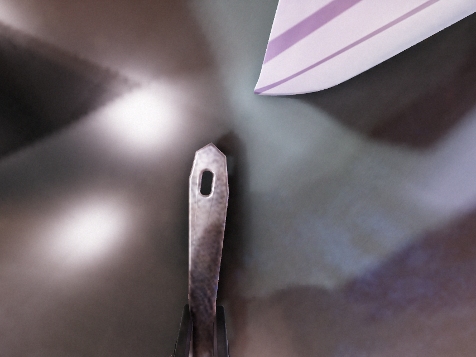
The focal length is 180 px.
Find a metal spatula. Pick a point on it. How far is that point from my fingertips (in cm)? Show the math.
Where the fingertips would meet: at (204, 320), depth ≈ 10.4 cm
Metal spatula: at (212, 215), depth ≈ 8.8 cm
Ahead = object depth - fingertip depth = 8.8 - 10.4 = -1.6 cm
Right of the fingertips ≈ 0.5 cm
Down from the fingertips ≈ -6.5 cm
Straight-line distance = √(ahead² + right² + down²) = √((-1.6)² + 0.5² + (-6.5)²) = 6.7 cm
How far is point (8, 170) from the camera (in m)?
0.103
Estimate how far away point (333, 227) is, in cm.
10.7
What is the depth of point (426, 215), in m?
0.105
